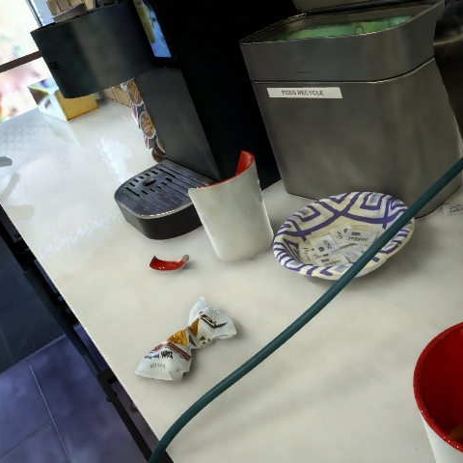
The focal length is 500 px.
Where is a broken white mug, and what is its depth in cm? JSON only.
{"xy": [238, 210], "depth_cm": 56.7}
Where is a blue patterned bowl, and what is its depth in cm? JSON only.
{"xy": [306, 223], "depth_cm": 58.8}
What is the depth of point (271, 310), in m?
0.514
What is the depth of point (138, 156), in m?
1.052
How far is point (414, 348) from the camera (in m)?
0.420
